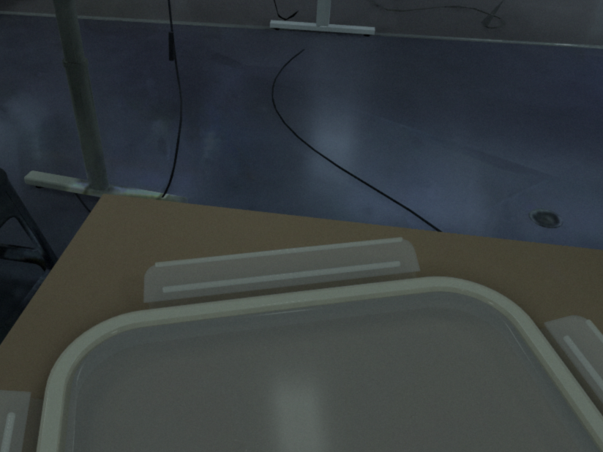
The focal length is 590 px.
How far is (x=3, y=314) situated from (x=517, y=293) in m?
1.437

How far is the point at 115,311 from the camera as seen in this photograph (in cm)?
25.1

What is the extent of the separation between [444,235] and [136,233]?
6.19 inches

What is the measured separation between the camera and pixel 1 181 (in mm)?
1231

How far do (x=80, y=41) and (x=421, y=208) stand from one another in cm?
111.3

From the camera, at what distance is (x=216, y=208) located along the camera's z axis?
0.315m

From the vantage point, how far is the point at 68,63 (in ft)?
5.156

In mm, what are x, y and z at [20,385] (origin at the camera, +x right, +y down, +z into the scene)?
(-106, 60, 218)

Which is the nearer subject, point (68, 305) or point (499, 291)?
point (68, 305)

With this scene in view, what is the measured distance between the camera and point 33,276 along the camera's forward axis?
1.543 metres

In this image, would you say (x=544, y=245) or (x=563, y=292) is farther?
(x=544, y=245)

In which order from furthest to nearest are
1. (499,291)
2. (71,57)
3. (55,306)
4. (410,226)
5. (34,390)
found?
(410,226) → (71,57) → (499,291) → (55,306) → (34,390)

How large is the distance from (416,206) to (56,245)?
109.4cm

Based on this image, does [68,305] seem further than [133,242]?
No

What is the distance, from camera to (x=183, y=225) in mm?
301

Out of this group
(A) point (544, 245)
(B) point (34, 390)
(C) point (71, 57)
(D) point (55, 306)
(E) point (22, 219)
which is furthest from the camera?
(C) point (71, 57)

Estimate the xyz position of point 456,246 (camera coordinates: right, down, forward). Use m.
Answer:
(0.078, 0.010, 0.300)

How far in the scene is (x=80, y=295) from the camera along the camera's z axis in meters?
0.257

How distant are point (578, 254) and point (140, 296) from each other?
215 millimetres

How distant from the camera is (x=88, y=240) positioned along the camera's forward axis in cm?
28.8

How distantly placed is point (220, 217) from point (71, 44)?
4.711ft

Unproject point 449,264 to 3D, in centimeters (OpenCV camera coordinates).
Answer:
(7.2, 1.9, 28.8)

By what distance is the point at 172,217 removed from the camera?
306 millimetres
